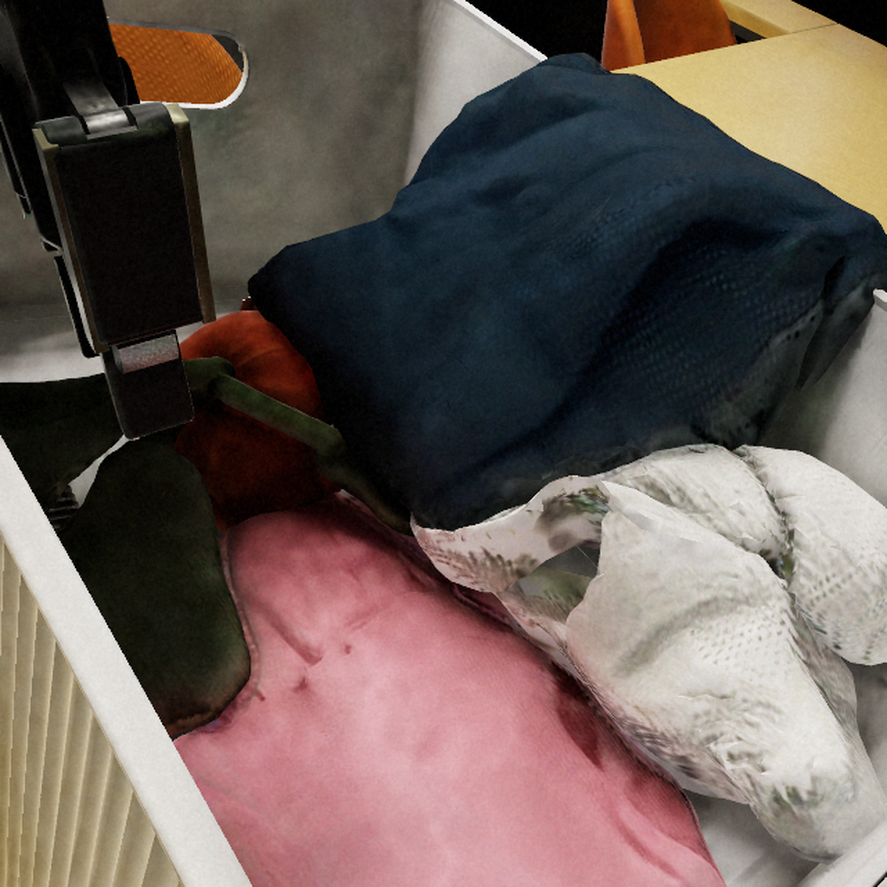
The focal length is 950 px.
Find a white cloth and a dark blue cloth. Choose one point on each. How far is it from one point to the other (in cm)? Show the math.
White cloth: at (699, 624), depth ≈ 28.1 cm
Dark blue cloth: at (505, 359), depth ≈ 28.7 cm
Offset across the image ≈ 9.7 cm
Depth offset = 28.7 - 28.1 = 0.6 cm
Straight-line distance = √(offset across the image² + depth offset²) = √(9.7² + 0.6²) = 9.7 cm
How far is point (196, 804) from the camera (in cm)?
10.5
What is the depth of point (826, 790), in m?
0.27
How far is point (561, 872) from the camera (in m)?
0.27
